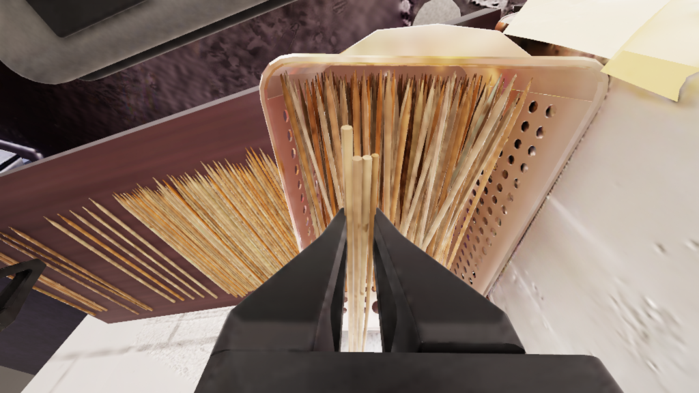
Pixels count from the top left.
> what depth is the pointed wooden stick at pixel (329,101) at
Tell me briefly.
That's 4.8 inches.
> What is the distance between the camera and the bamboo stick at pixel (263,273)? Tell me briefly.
Looks like 14.5 inches.
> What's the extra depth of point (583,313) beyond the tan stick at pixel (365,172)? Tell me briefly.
1.7 inches more distance.
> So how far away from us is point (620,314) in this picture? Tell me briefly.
Looks like 4.3 inches.
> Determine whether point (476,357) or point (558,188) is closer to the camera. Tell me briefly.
I'd say point (476,357).
